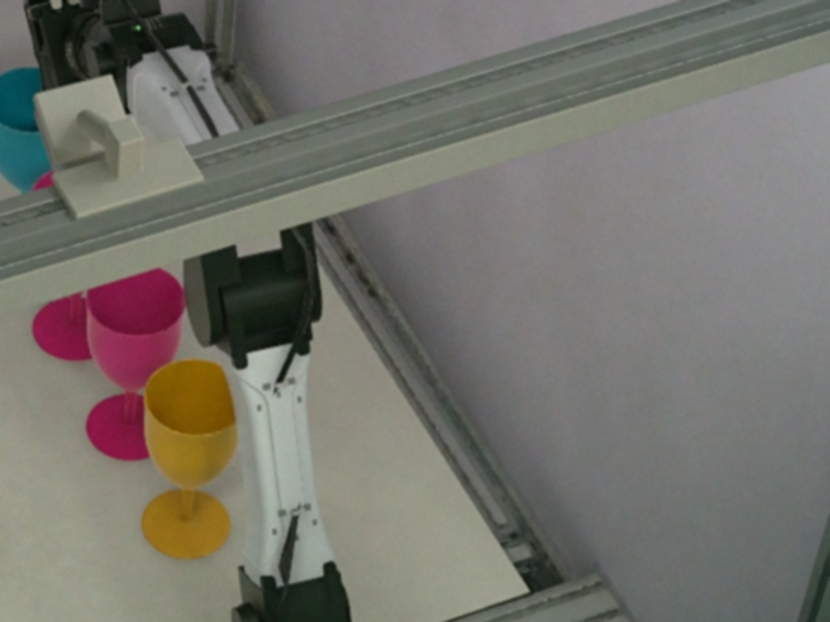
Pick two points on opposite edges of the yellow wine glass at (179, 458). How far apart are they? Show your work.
True span ≈ 6.6 cm
Edge pixels: (150, 458), (231, 459)
Span in pixels = √((231 − 150)² + (459 − 458)²) = 81 px
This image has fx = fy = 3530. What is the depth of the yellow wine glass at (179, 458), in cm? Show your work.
Depth = focal length × true span / span in pixels = 3530 × 6.6 / 81 = 287.6 cm
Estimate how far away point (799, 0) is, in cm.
201.4
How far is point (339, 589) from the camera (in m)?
2.752
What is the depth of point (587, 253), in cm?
282.3
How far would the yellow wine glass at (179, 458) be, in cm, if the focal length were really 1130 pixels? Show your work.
Depth = focal length × true span / span in pixels = 1130 × 6.6 / 81 = 92.1 cm
